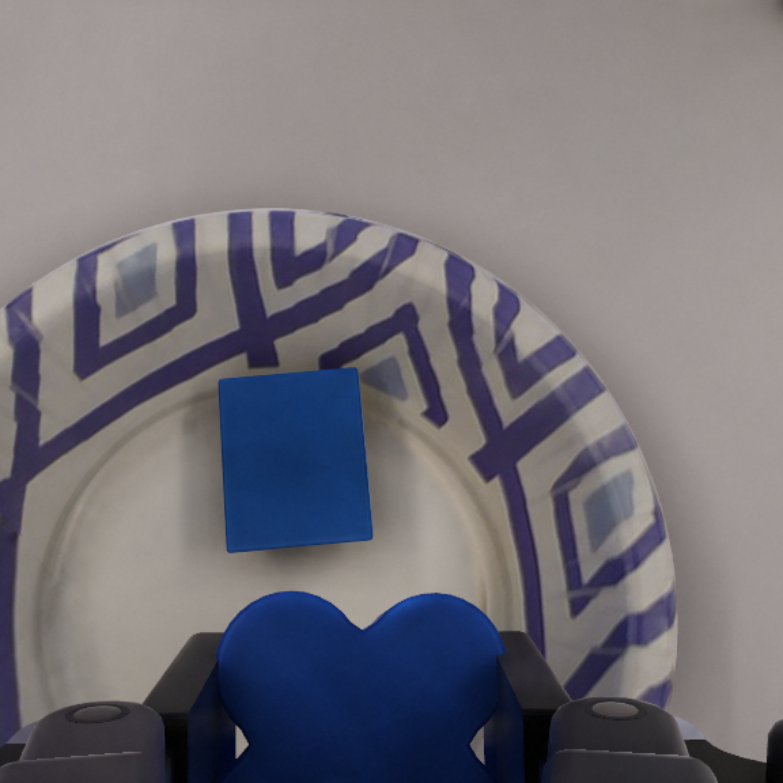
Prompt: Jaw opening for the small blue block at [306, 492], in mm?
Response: Looks like 30 millimetres.

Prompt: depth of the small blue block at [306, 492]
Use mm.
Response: That's 198 millimetres.

